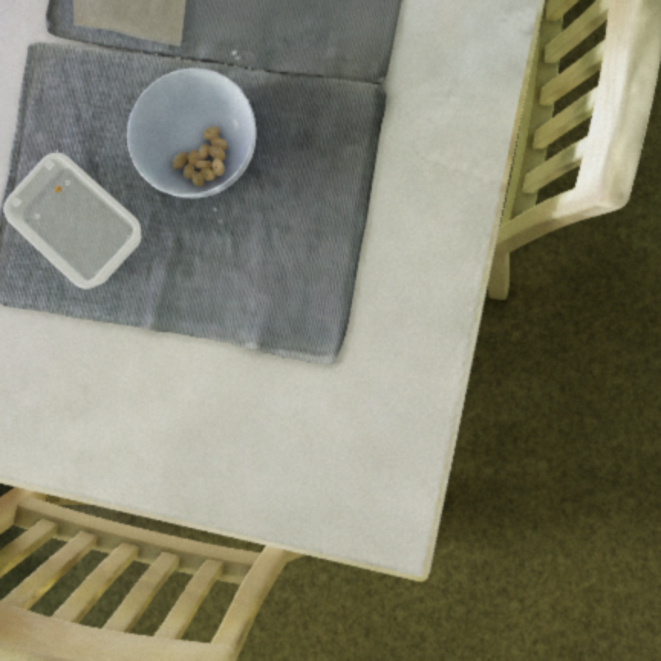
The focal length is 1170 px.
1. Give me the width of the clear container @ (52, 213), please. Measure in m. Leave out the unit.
0.10
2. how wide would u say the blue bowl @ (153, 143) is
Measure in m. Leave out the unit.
0.15
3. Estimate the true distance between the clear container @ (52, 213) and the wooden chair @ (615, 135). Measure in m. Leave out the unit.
0.67
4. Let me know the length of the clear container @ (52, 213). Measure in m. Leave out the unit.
0.16
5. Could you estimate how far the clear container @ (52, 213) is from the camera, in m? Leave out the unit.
1.42
